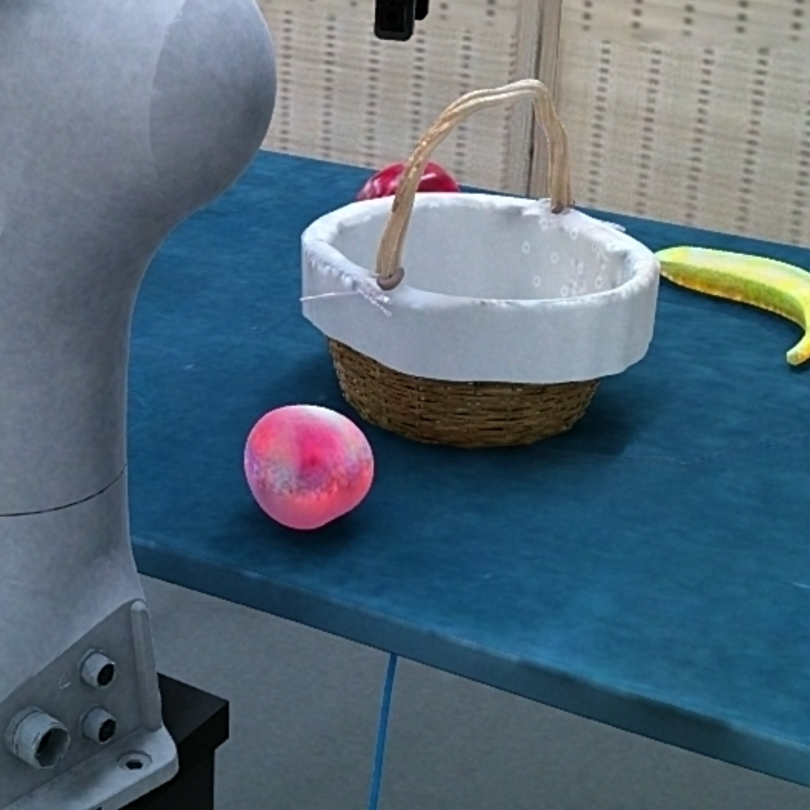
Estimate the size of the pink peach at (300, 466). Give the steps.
True span: about 7.4 cm
Opposite edges: (252, 490), (363, 435)
Span in the image = sqrt((363 - 252)^2 + (490 - 435)^2) = 124 px
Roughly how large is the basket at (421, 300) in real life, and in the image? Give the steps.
True span: about 21.2 cm
Opposite edges: (338, 378), (588, 215)
Span in the image = sqrt((588 - 338)^2 + (378 - 215)^2) = 298 px
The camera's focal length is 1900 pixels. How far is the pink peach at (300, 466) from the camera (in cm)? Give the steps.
Depth = focal length * true span / span in the image = 1900 * 7.4 / 124 = 113.4 cm
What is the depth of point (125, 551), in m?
0.893
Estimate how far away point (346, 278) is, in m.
1.228
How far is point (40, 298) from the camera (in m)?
0.792
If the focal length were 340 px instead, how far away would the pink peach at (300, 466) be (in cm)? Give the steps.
Depth = focal length * true span / span in the image = 340 * 7.4 / 124 = 20.3 cm
